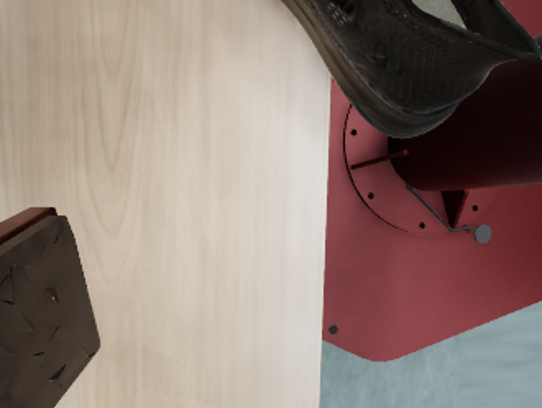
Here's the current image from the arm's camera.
Prompt: Give an estimate of the distance between point <424, 152> and the dark sneaker located at <383, 38>.
Response: About 13.0 inches.

Prompt: Determine the distance from point <337, 58> to point <454, 252>.
Response: About 18.7 inches.

Prompt: the depth at the dark sneaker located at <383, 38>?
Response: About 9.4 inches.

Prompt: Distance between point <419, 198> and point <344, 313> please
Response: About 7.5 inches.

Prompt: What's the spatial distance between point <426, 160> and point <416, 313>?
Response: About 9.5 inches.

Prompt: Say the depth of point <416, 313>.
Response: About 26.1 inches.

Prompt: 50 inches: is point <424, 152> farther than that from the camera? Return a boolean.
Response: False

